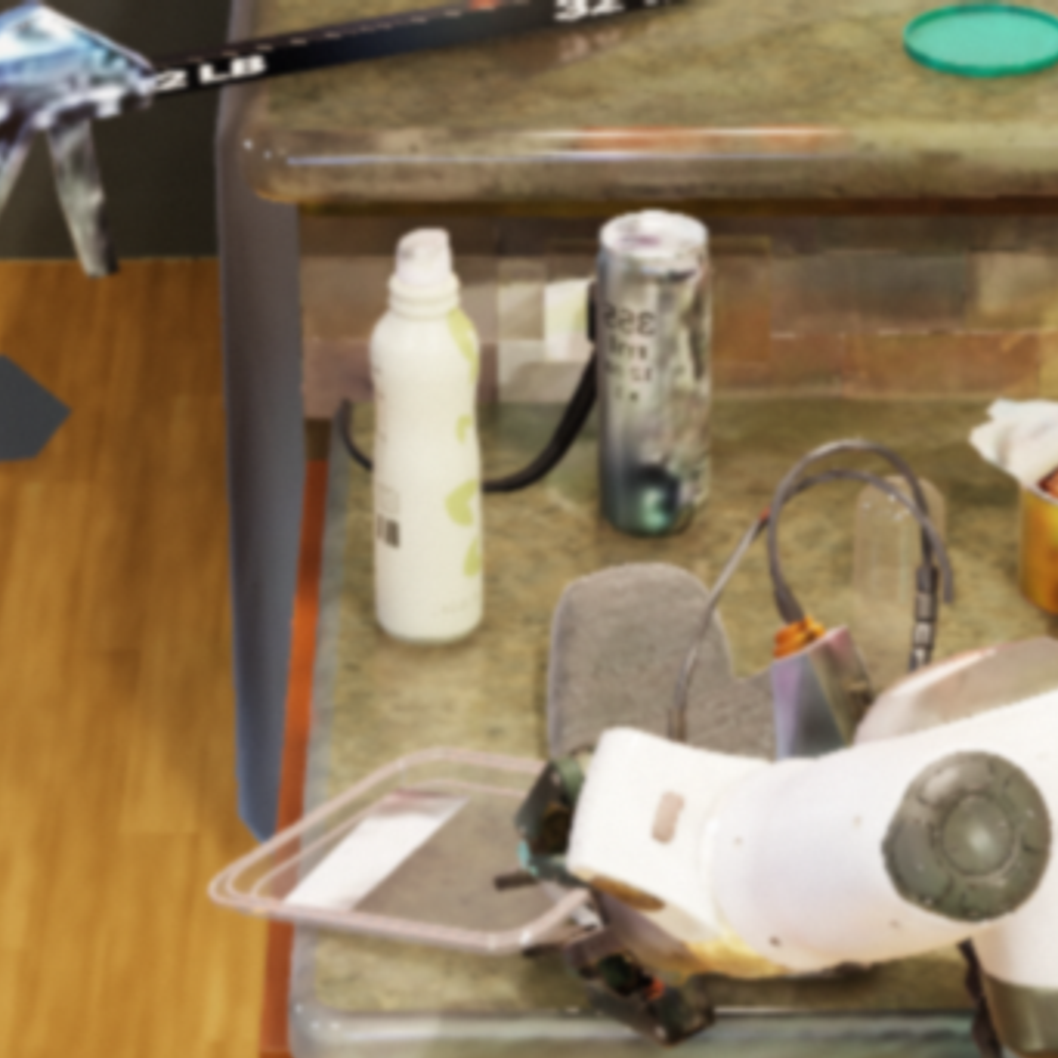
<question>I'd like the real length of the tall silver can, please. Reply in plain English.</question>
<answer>I make the tall silver can about 0.16 m.</answer>
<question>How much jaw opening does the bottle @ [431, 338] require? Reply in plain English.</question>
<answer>Best guess: 0.05 m.</answer>
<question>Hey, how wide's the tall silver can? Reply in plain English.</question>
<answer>That'd be about 0.06 m.</answer>
